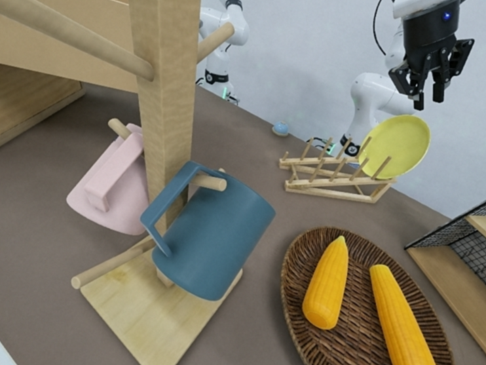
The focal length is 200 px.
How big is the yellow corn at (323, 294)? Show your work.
Real size ≈ 16.5 cm
Edges: (316, 326), (338, 236)
Apparent size = √((338 - 316)² + (326 - 236)²) = 93 px
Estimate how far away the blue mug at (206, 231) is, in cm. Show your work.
Real size ≈ 9.1 cm
Edges: (155, 197), (247, 259)
Apparent size = √((247 - 155)² + (259 - 197)²) = 111 px
Depth = focal length · real size / apparent size = 200 · 9.1 / 111 = 16.4 cm
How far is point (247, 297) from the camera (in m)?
0.311
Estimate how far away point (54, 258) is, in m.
0.280
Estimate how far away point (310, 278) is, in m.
0.358
